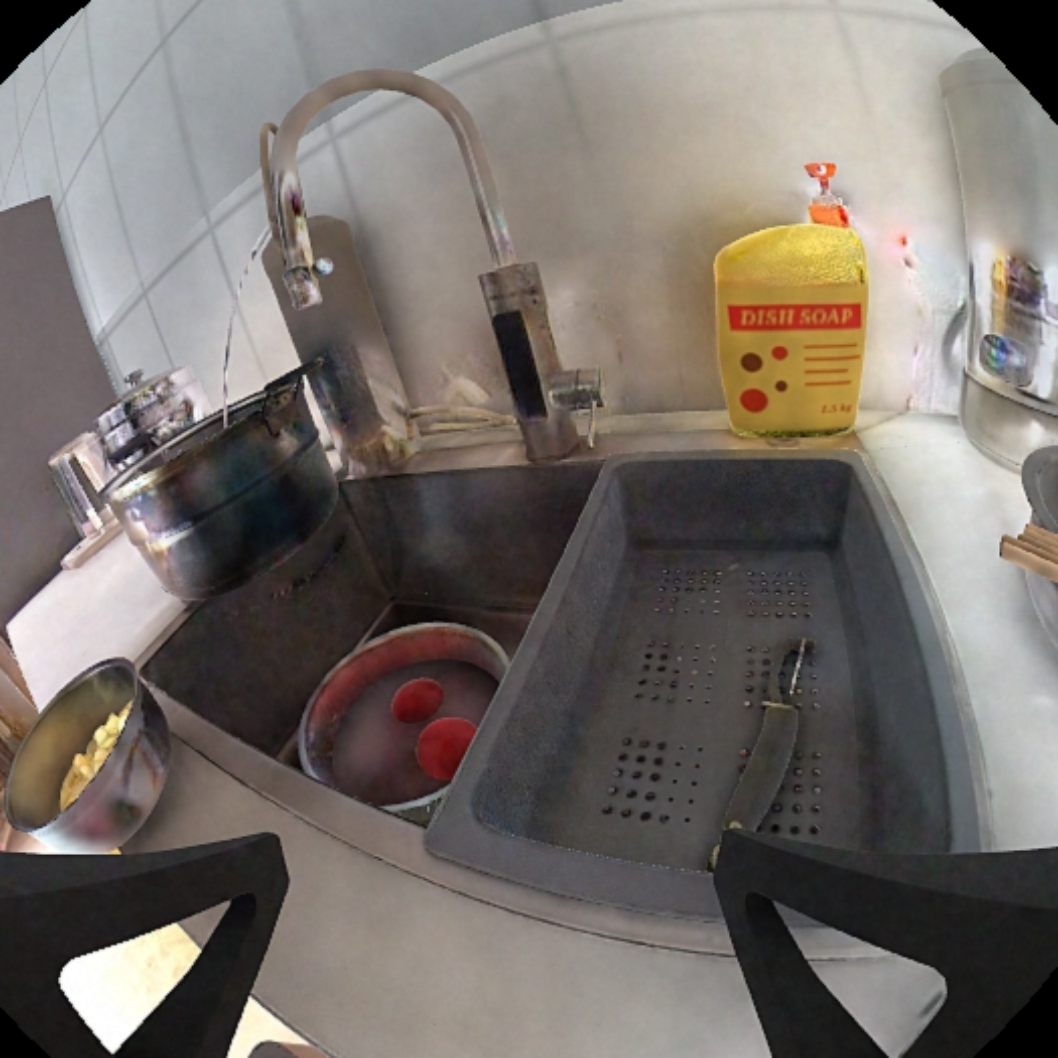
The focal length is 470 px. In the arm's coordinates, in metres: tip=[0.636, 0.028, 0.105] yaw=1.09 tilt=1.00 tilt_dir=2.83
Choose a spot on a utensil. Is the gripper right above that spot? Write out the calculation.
Utensil: pixel (756, 774)
Going straight down, the gripper lands at: (574, 944)
Error right in the image ~ 0.103 m
Error up in the image ~ 0.085 m
Image right, in the arm's axes = (cos(yaw), sin(yaw)) = (cos(1.09), sin(1.09)) = (0.462, 0.887)
Image up, in the arm's axes = (-sin(yaw), cos(yaw)) = (-0.887, 0.462)
Move = error right * image right + error up * image up = 0.103 * (0.462, 0.887) + 0.085 * (-0.887, 0.462) = (-0.028, 0.131) m
Goal = tip + move = (0.636, 0.028) + (-0.028, 0.131) = (0.608, 0.159) m
Distance to move = sqrt((-0.028)**2 + 0.131**2) = 0.134 m
Lined up (within 0.02 m)? 0.134 >= 0.02, so no
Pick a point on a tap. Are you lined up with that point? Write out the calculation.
Tap: pixel (524, 363)
Going straight down, the gripper lands at: (574, 944)
Error right in the image ~ 0.017 m, after correcting for the viewing angle (in raw pixels, the point is left of the landing spot)
Error up in the image ~ 0.408 m
Image right, in the arm's axes = (cos(yaw), sin(yaw)) = (cos(1.09), sin(1.09)) = (0.462, 0.887)
Image up, in the arm's axes = (-sin(yaw), cos(yaw)) = (-0.887, 0.462)
Move = error right * image right + error up * image up = 0.017 * (0.462, 0.887) + 0.408 * (-0.887, 0.462) = (-0.354, 0.204) m
Goal = tip + move = (0.636, 0.028) + (-0.354, 0.204) = (0.282, 0.232) m
Distance to move = sqrt((-0.354)**2 + 0.204**2) = 0.409 m
Lined up (within 0.02 m)? 0.409 >= 0.02, so no
